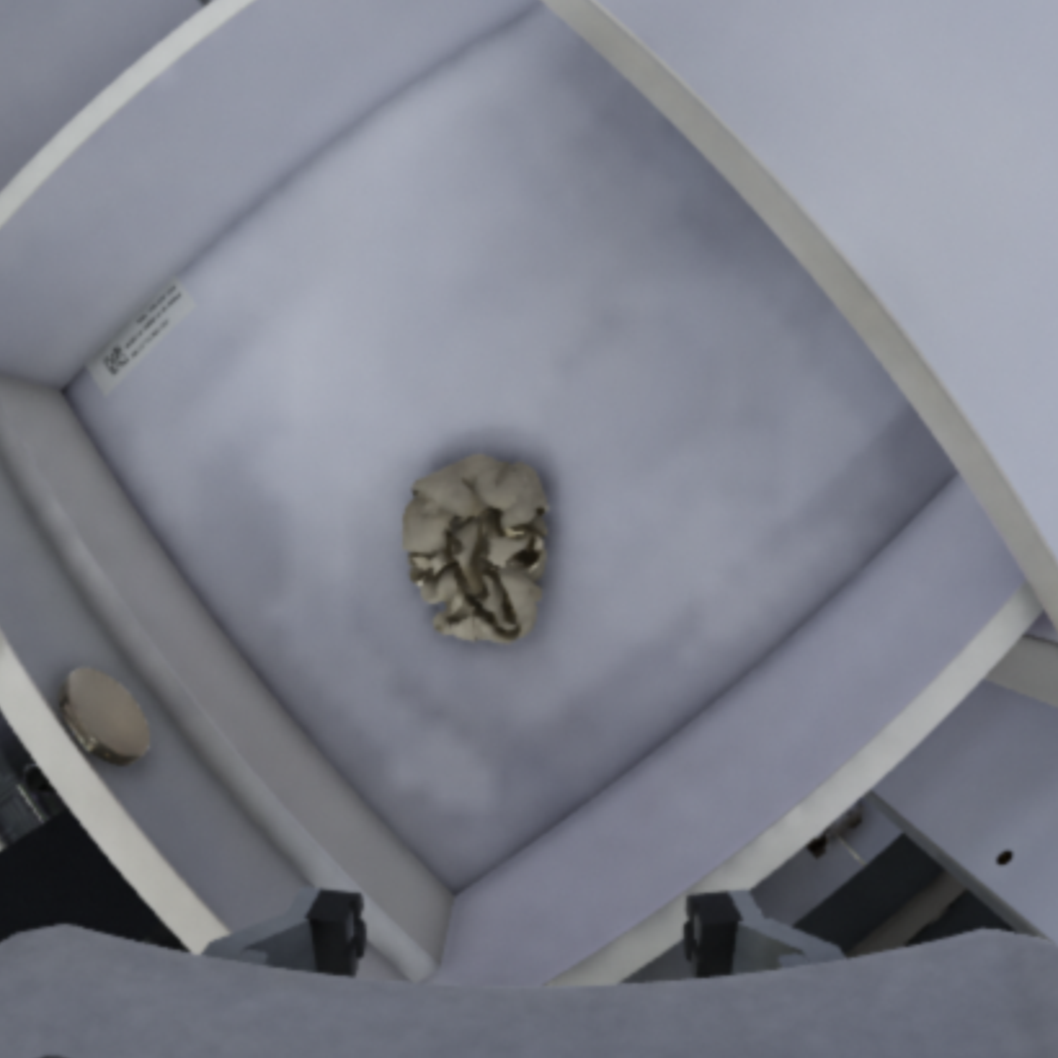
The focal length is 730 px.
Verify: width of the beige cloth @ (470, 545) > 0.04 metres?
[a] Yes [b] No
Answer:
[a] Yes
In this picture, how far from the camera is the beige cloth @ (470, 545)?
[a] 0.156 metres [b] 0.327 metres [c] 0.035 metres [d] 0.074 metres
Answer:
[b] 0.327 metres
